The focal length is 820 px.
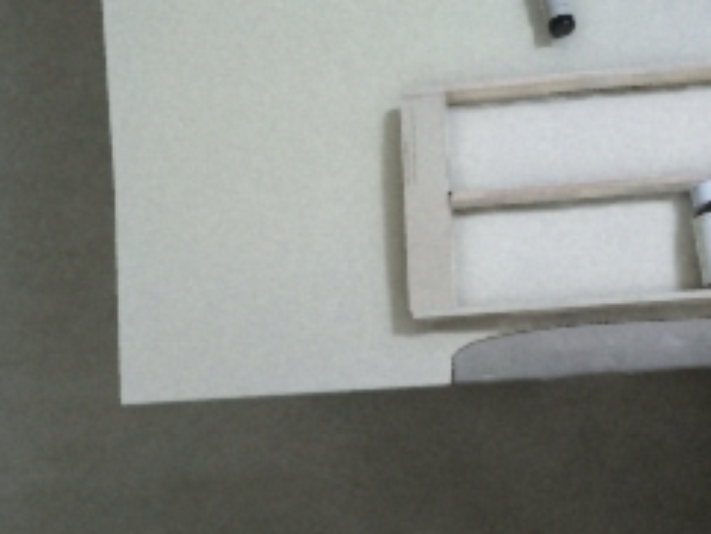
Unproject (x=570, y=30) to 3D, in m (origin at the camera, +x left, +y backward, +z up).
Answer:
(-0.174, -0.663, 0.185)

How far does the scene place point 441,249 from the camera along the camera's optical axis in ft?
2.072

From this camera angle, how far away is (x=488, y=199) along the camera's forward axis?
63.6 cm

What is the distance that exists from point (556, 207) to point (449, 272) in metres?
0.099

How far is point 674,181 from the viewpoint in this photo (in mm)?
601

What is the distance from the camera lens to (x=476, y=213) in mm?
654

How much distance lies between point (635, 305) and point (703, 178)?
0.342ft

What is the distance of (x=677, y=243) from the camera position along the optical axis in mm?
610

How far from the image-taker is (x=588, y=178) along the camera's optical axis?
63.8 cm

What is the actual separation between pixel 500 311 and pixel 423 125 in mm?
161

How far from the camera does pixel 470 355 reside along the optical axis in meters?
0.633

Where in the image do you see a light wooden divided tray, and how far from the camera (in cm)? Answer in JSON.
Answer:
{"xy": [505, 202], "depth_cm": 64.4}

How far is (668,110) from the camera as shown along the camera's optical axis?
635mm

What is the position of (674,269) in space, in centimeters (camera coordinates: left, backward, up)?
(-24.3, -60.6, -0.3)
